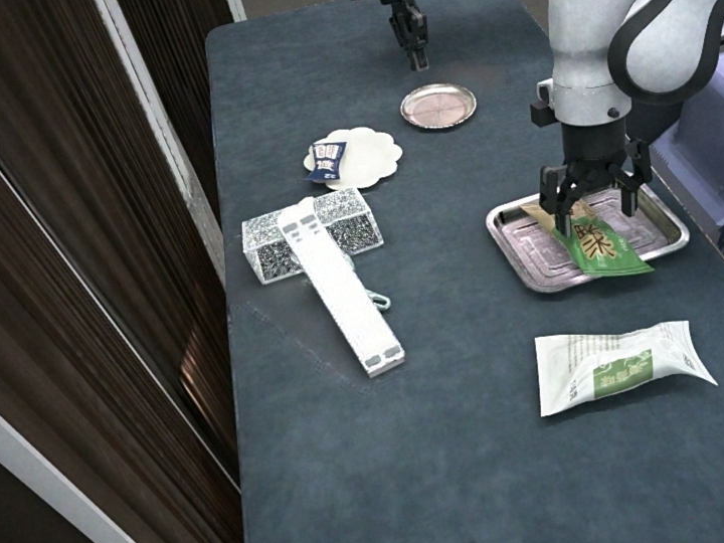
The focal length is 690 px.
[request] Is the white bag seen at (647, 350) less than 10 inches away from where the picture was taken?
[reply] no
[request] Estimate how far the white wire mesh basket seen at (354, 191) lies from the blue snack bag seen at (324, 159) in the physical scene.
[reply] 4.4 inches
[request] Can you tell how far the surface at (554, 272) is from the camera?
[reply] 37.4 inches
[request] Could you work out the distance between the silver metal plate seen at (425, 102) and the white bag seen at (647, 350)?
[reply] 25.9 inches
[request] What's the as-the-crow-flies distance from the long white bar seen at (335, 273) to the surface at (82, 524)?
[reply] 25.9 inches
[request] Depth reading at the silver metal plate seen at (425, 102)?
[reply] 49.7 inches
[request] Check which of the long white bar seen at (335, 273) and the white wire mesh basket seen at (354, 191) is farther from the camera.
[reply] the white wire mesh basket
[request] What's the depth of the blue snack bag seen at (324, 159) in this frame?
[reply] 45.1 inches
